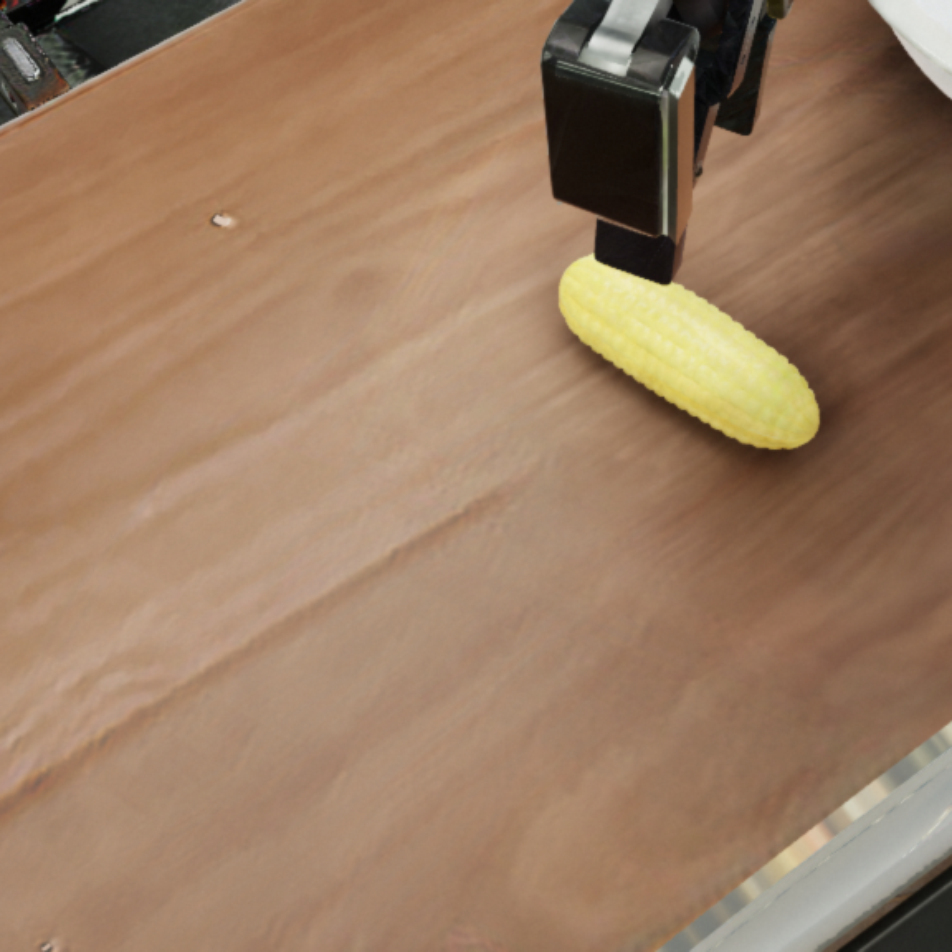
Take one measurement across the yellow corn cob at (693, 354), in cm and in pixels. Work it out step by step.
True size ≈ 8.9 cm
Endpoints: (563, 272), (816, 432)
Size in pixels = √((816 − 563)² + (432 − 272)²) = 299 px
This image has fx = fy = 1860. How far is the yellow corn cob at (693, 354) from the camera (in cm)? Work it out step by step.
Depth = focal length × true size / size in pixels = 1860 × 8.9 / 299 = 55.4 cm
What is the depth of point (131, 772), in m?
0.51
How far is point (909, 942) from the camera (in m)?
0.59
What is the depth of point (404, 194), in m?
0.59
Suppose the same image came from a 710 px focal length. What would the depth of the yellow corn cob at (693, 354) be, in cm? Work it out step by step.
Depth = focal length × true size / size in pixels = 710 × 8.9 / 299 = 21.1 cm
